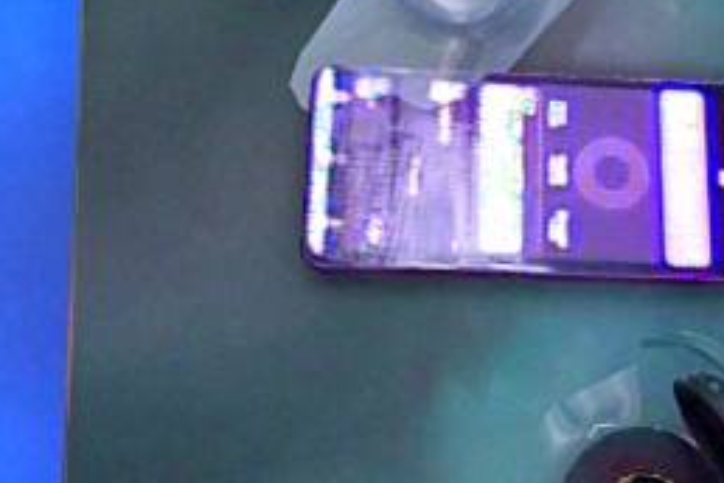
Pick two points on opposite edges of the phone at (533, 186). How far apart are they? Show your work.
Real size ~ 8.0 cm
Edge pixels: (529, 280), (538, 73)
Apparent size = sqrt((538 - 529)**2 + (280 - 73)**2) = 207 px
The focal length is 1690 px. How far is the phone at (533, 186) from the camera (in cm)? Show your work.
Distance from the camera = focal length * real size / apparent size = 1690 * 8.0 / 207 = 65.3 cm
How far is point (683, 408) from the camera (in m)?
0.57
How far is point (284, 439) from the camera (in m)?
0.57
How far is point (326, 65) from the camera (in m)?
0.62
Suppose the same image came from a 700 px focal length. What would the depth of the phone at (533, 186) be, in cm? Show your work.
Distance from the camera = focal length * real size / apparent size = 700 * 8.0 / 207 = 27.1 cm
